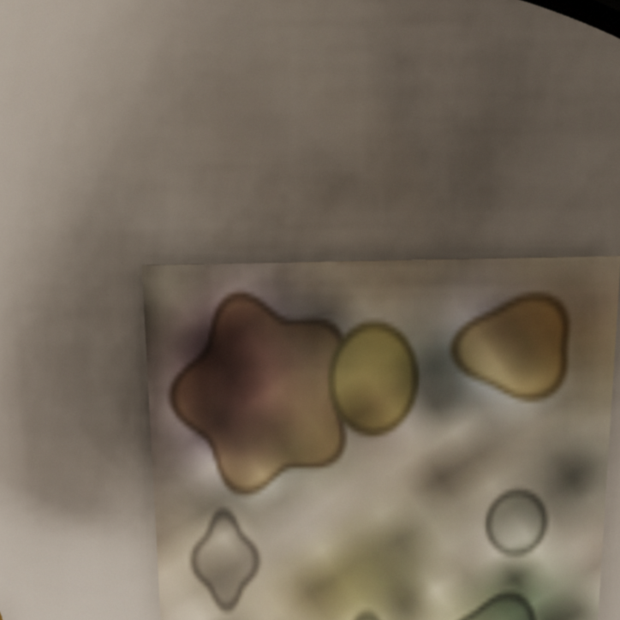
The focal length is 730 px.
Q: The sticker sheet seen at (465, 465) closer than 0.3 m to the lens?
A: Yes
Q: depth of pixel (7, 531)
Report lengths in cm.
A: I'd say 11.2 cm.
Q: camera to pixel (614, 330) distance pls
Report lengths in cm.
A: Depth: 10.9 cm.
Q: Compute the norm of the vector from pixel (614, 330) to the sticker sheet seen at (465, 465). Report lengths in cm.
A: 2.9 cm
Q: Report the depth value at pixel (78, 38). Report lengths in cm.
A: The depth is 10.3 cm.
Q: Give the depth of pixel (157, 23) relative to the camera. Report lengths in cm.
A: Estimated at 10.3 cm.
